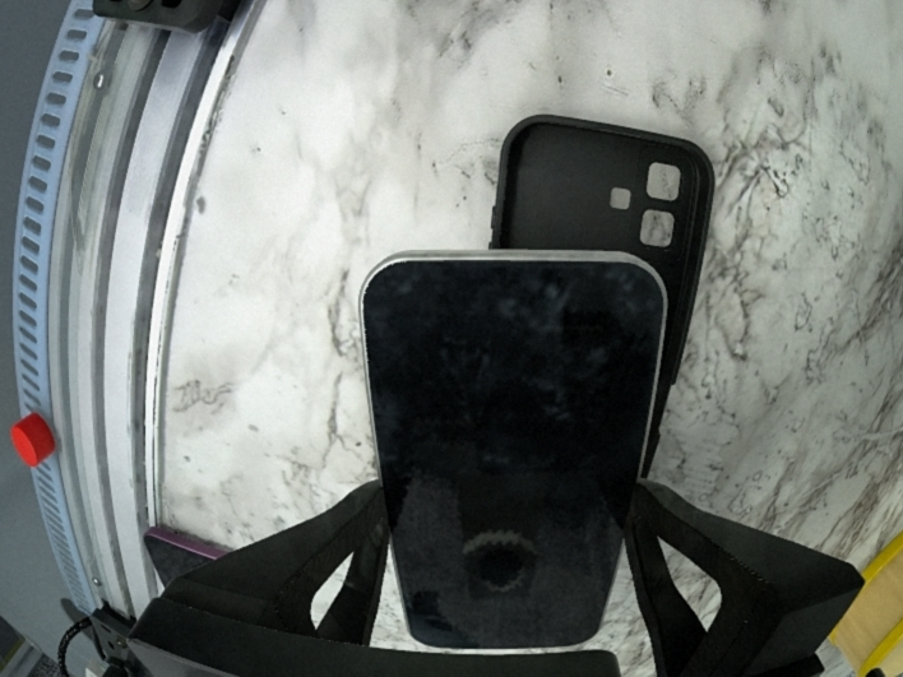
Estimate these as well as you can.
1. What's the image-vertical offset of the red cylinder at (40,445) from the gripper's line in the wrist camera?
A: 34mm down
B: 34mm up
A: 34mm down
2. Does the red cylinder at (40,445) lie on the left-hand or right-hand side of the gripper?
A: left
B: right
A: left
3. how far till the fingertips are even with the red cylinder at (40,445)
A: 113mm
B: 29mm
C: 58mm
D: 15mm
B: 29mm
